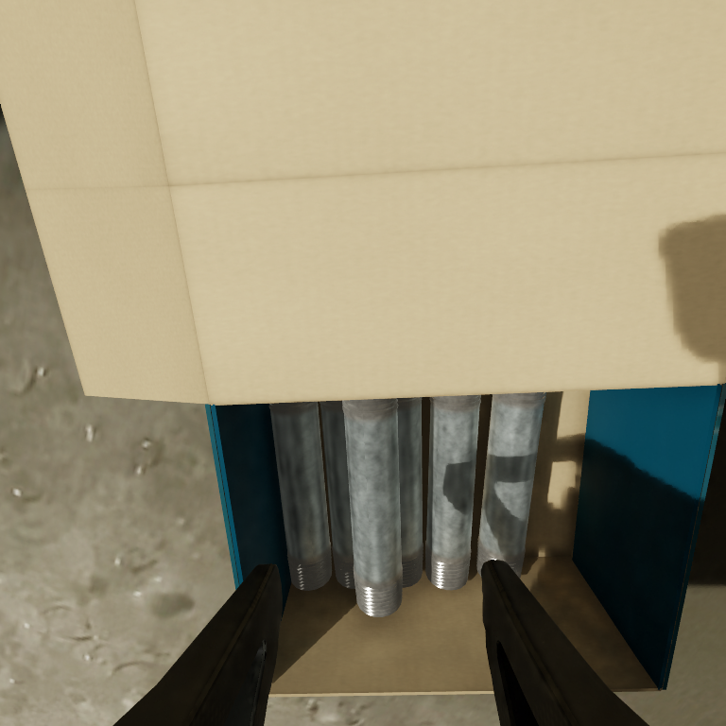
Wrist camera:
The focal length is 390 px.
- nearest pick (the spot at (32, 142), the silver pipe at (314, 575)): the spot at (32, 142)
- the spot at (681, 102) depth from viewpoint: 8.2 cm
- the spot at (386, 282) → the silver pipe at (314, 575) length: 13.6 cm
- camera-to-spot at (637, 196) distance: 8.8 cm
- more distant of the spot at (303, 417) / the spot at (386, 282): the spot at (303, 417)
